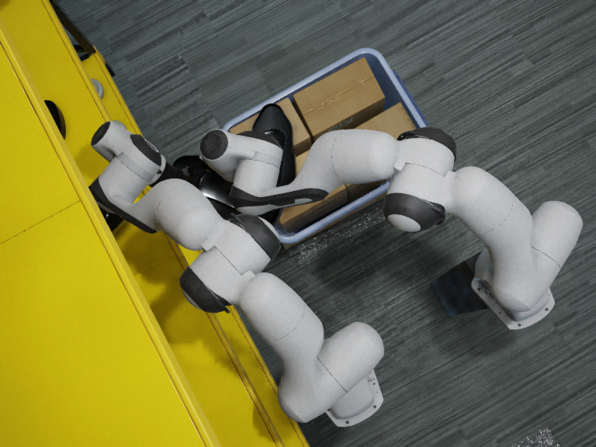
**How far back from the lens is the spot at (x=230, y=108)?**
roughly 2.85 m

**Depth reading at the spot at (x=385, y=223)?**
roughly 2.74 m

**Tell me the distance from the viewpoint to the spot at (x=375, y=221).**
roughly 2.74 m

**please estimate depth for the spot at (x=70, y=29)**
roughly 2.47 m

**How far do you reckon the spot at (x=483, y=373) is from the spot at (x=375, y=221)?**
roughly 0.68 m

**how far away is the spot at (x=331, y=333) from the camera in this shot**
roughly 2.69 m

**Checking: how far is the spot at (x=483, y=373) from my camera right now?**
roughly 2.63 m

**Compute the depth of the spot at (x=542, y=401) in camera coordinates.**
roughly 2.60 m

